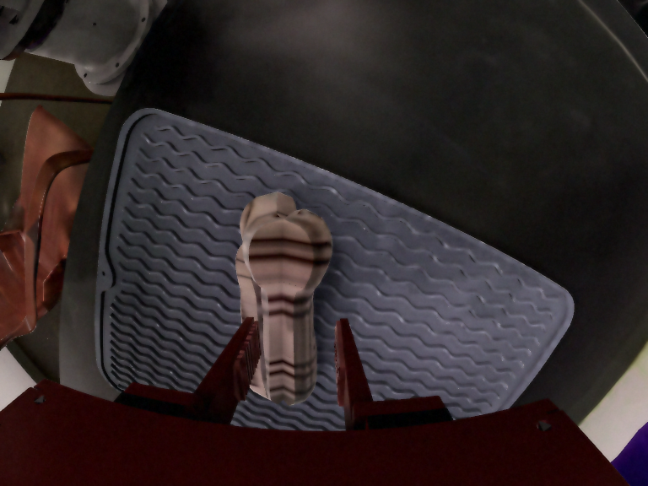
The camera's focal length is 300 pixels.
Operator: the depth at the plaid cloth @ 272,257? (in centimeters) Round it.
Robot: 16 cm.
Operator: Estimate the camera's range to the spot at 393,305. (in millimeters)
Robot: 207 mm.
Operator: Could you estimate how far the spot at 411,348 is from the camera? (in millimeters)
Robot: 214 mm.
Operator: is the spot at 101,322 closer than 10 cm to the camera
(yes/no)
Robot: No.
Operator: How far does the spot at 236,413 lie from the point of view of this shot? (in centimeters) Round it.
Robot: 24 cm.
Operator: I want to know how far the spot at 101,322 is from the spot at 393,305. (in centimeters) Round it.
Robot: 28 cm.
